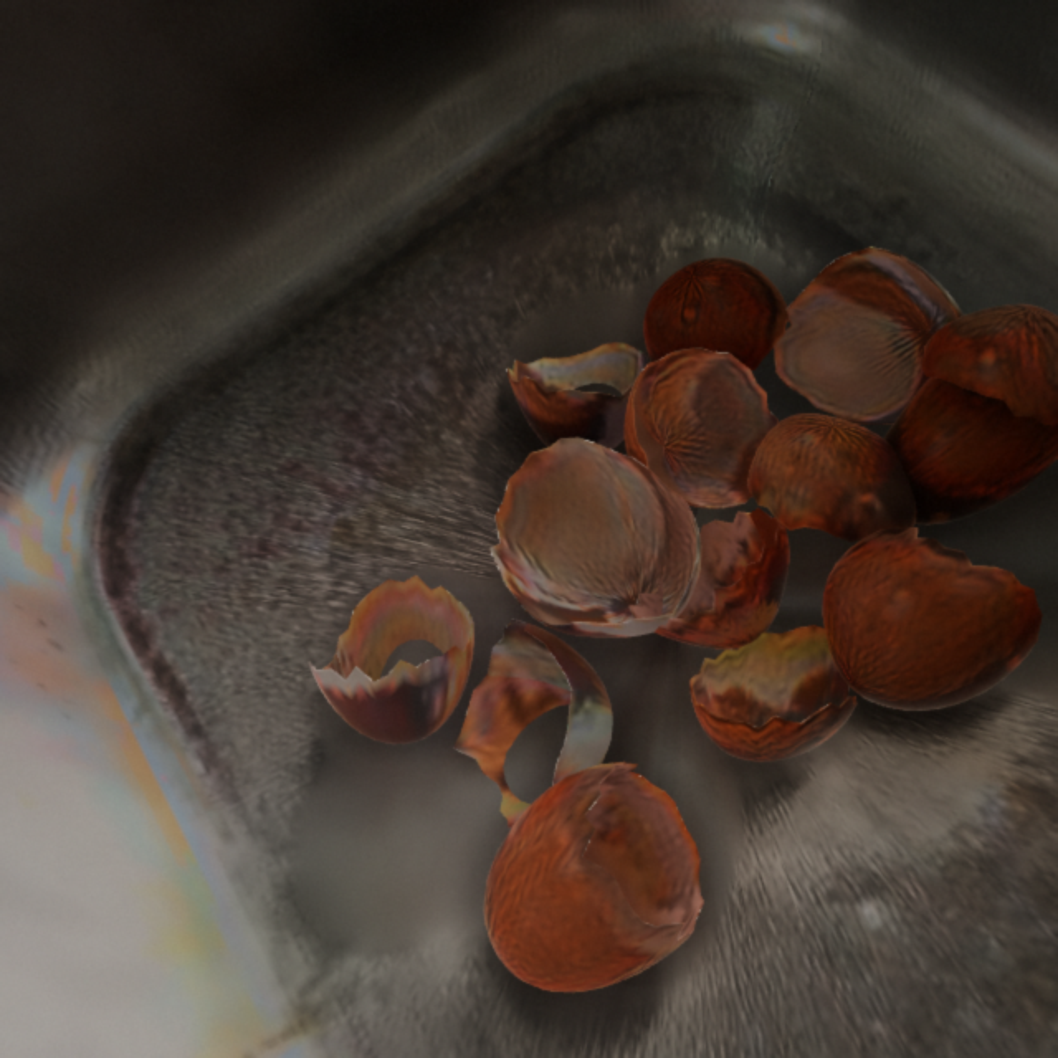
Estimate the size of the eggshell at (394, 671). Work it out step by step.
True span ≈ 4.5 cm
Edges: (349, 725), (456, 598)
Span in the image = √((456 − 349)² + (725 − 598)²) = 166 px
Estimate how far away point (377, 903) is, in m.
0.265
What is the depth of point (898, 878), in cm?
24.0
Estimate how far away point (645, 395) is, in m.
0.286
